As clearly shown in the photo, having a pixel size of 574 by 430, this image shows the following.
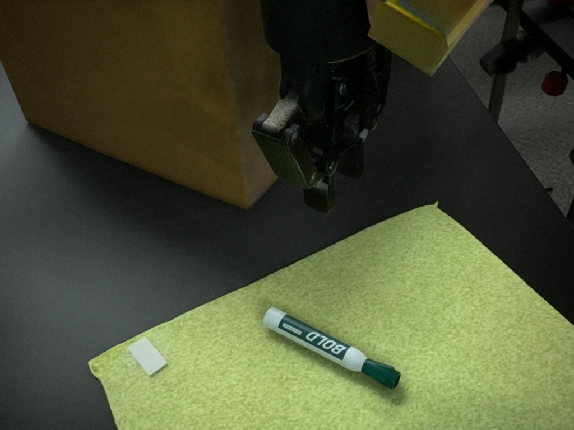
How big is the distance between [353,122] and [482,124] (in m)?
0.344

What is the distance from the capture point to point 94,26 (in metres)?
0.607

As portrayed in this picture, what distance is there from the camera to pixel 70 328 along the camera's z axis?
58.0 centimetres

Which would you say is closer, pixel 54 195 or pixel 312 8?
pixel 312 8

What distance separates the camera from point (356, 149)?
1.489 feet

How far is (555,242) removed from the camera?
0.605 meters

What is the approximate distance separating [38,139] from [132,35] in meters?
0.269

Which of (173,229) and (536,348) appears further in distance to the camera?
(173,229)

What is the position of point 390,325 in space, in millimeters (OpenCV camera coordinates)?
(89, 95, 551)

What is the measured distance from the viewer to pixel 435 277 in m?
0.583

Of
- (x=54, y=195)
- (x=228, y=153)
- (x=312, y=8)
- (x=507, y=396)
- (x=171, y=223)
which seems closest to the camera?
(x=312, y=8)

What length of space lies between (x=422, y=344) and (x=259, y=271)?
0.167 meters

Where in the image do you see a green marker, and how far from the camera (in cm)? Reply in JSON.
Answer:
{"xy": [341, 354], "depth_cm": 51.5}

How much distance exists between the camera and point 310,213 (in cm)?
65.8

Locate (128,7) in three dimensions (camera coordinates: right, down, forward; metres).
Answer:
(-0.139, -0.183, 0.563)

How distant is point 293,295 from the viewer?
582 mm

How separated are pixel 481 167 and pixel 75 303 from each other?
1.430 ft

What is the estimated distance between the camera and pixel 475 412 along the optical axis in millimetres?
489
